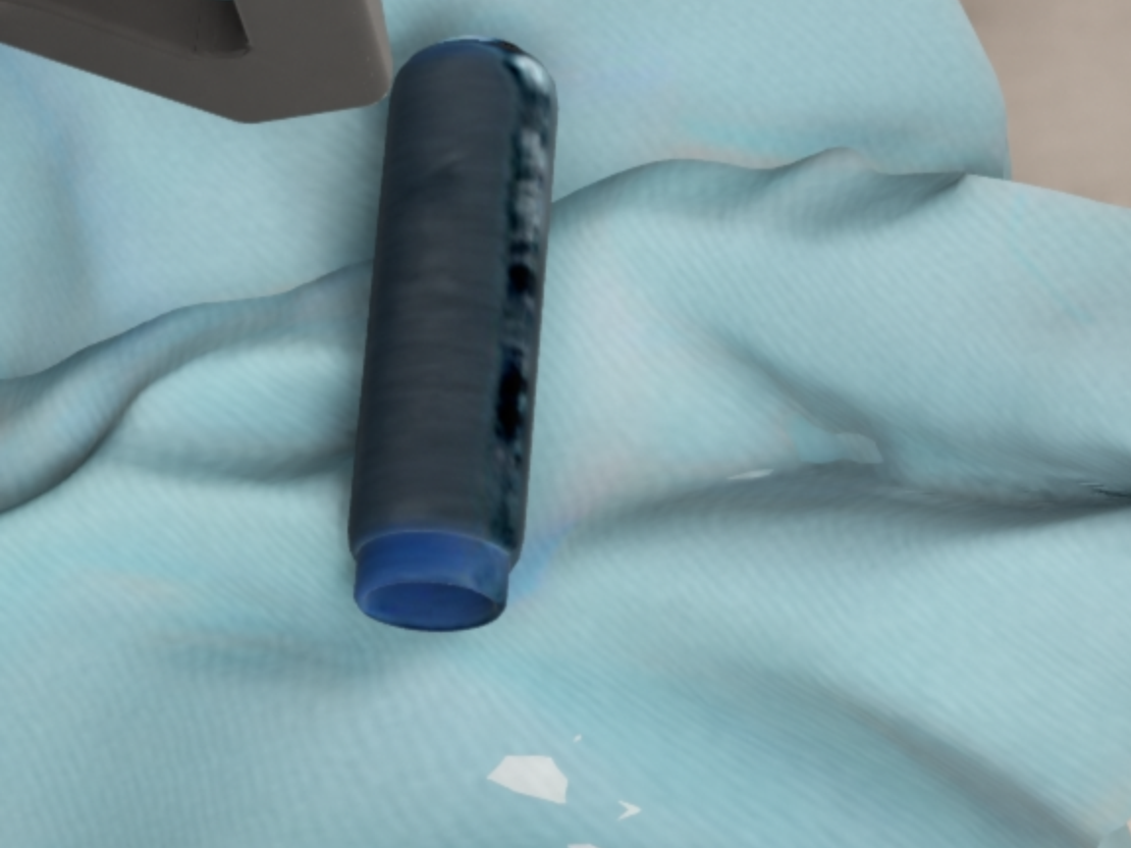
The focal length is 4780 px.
Query: Can you estimate how long the dark thread spool at 429,395 is (cm)? Just the number.
Result: 6.1
Query: Determine the physical width of the dark thread spool at 429,395. (in cm) Just the number.
Result: 1.7
Query: What's the distance to the dark thread spool at 429,395 from the camera position (cm)? Just the number.
Result: 47.0
